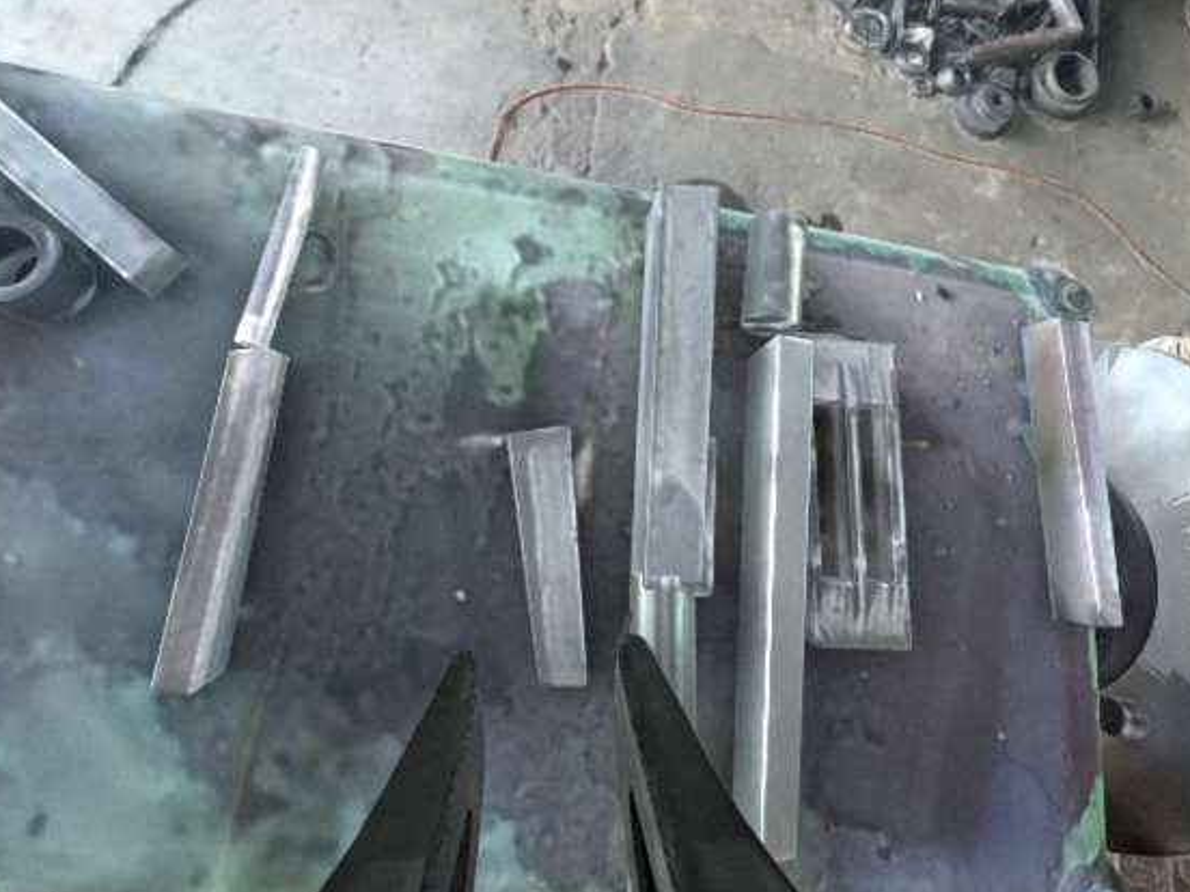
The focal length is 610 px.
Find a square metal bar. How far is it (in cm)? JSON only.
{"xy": [766, 615], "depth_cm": 12.6}
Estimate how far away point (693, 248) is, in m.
0.141
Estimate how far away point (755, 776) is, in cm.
12.3
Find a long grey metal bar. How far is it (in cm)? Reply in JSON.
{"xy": [682, 464], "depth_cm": 13.0}
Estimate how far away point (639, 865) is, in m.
0.078
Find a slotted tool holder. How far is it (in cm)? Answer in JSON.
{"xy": [850, 546], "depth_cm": 13.5}
